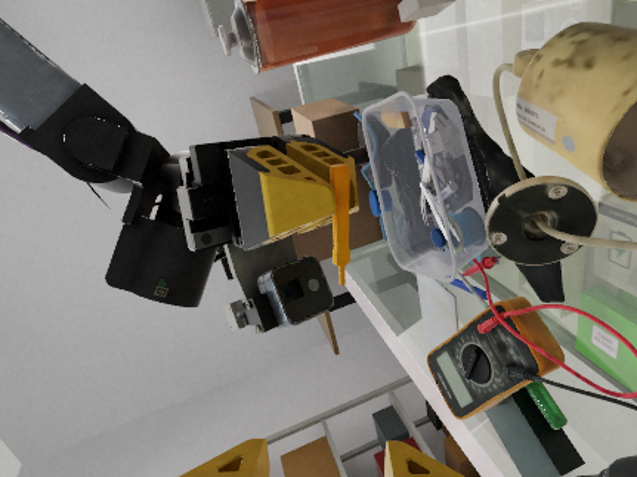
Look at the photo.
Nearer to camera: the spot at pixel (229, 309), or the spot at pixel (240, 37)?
The spot at pixel (229, 309)
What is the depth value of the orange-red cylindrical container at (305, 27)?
36cm
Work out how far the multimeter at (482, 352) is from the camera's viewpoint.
37cm
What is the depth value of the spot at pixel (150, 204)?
36cm
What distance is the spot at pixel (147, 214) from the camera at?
36cm
